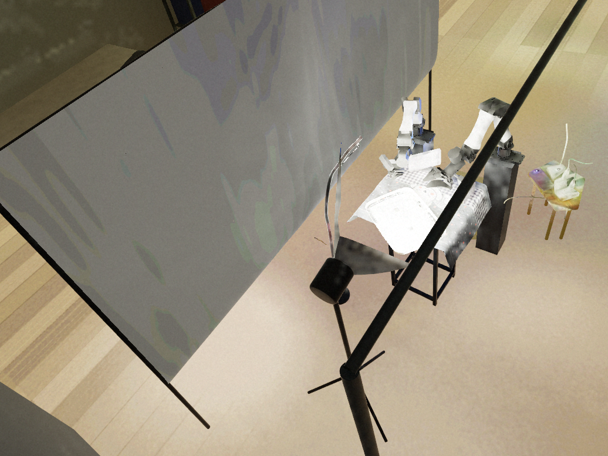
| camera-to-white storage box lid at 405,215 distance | 2.38 m |
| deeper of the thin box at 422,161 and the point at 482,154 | the thin box at 422,161 |
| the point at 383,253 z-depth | 2.29 m |
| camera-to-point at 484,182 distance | 2.65 m |
